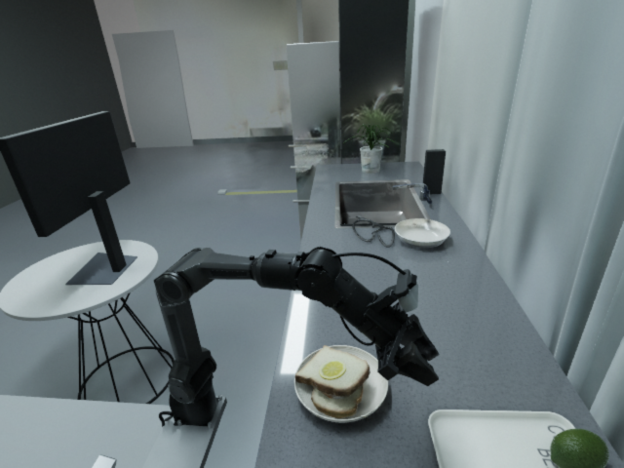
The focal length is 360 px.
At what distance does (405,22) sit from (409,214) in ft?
3.451

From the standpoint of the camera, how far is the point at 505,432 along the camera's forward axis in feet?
2.203

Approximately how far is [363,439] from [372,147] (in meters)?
1.690

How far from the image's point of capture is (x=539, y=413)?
69.0 centimetres

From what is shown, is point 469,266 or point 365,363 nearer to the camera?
point 365,363

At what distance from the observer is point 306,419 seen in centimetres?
72.0

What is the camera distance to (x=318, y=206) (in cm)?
171.5

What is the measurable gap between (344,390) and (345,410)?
1.68 inches

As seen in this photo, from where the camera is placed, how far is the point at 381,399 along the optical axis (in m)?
0.727

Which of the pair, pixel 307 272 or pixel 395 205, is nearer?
pixel 307 272

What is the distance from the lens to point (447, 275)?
114.4 cm

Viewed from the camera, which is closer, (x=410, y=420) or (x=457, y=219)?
(x=410, y=420)

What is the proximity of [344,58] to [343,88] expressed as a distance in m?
0.161

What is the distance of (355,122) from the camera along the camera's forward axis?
2.227 metres

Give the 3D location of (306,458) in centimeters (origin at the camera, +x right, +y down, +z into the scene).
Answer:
(-1.0, 40.3, 65.1)

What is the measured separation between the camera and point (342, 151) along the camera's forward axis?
2.312 metres

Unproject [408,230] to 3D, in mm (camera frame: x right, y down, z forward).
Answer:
(375, -13, 1417)
